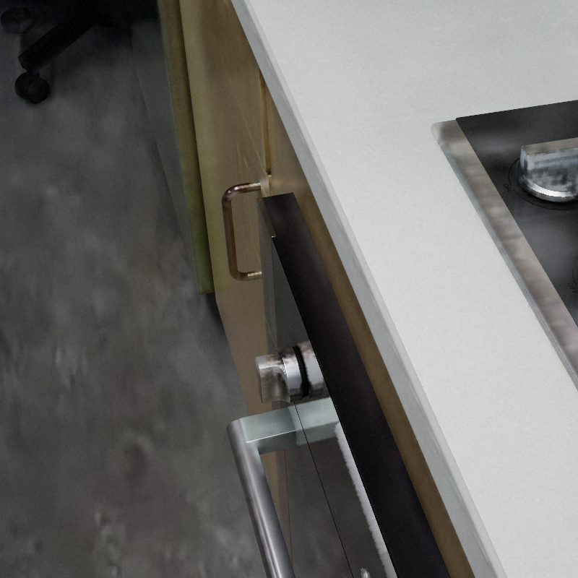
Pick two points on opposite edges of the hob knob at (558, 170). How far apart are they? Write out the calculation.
Actual size ≈ 3.2 cm
Endpoints: (554, 140), (564, 202)
Apparent size = √((564 − 554)² + (202 − 140)²) = 63 px
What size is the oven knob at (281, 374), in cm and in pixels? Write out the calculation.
Actual size ≈ 3.2 cm
Endpoints: (257, 379), (304, 371)
Apparent size = √((304 − 257)² + (379 − 371)²) = 48 px
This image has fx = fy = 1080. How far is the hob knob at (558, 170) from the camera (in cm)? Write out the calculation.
Depth = focal length × actual size ÷ apparent size = 1080 × 3.2 ÷ 63 = 54.9 cm
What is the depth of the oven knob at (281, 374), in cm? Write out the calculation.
Depth = focal length × actual size ÷ apparent size = 1080 × 3.2 ÷ 48 = 72.0 cm
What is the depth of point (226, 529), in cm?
141.6
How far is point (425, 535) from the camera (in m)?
0.564
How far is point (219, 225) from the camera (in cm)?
129.6
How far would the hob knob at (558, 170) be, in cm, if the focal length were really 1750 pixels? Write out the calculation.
Depth = focal length × actual size ÷ apparent size = 1750 × 3.2 ÷ 63 = 88.9 cm
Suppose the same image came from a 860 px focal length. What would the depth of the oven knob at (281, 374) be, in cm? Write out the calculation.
Depth = focal length × actual size ÷ apparent size = 860 × 3.2 ÷ 48 = 57.3 cm
